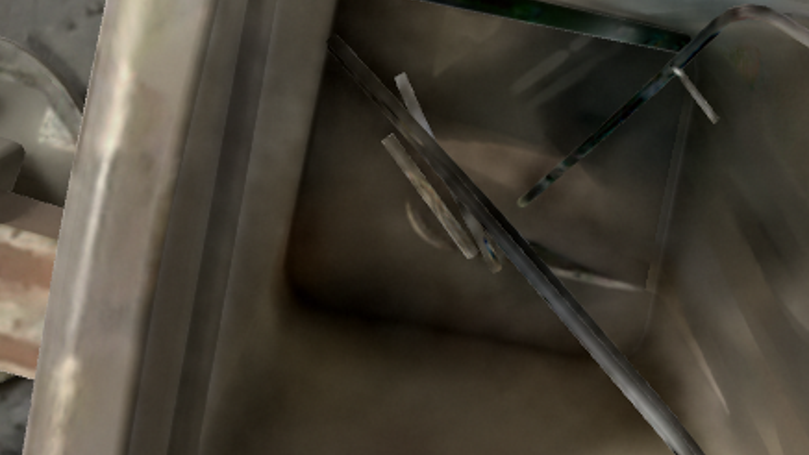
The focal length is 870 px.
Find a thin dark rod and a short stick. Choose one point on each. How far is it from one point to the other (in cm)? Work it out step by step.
Thin dark rod: at (563, 167), depth ≈ 27.1 cm
Short stick: at (391, 141), depth ≈ 28.8 cm
Gap in the image plane ≈ 5.5 cm
Depth gap = 28.8 − 27.1 = 1.7 cm
Distance = √(gap in the image plane² + depth gap²) = √(5.5² + 1.7²) = 5.8 cm
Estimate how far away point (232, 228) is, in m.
0.172
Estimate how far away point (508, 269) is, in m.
0.301
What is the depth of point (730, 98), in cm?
28.5
